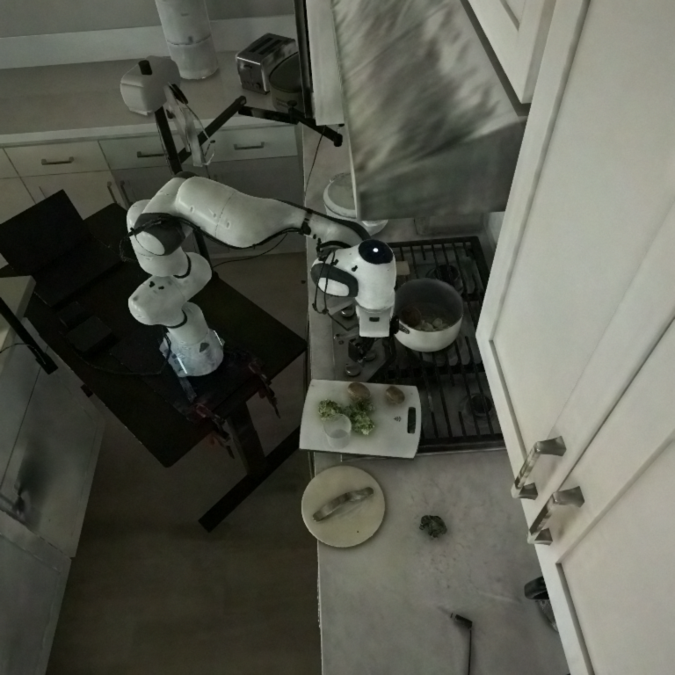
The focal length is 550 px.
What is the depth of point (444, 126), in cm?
73.6
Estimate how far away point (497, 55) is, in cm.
74.9
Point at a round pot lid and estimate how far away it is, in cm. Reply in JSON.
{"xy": [334, 515], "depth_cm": 130.9}
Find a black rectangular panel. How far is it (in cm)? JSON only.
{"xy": [32, 244], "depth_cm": 208.8}
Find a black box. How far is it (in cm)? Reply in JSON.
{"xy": [97, 331], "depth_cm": 189.2}
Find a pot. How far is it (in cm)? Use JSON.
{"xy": [425, 298], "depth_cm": 164.1}
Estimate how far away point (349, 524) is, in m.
1.295
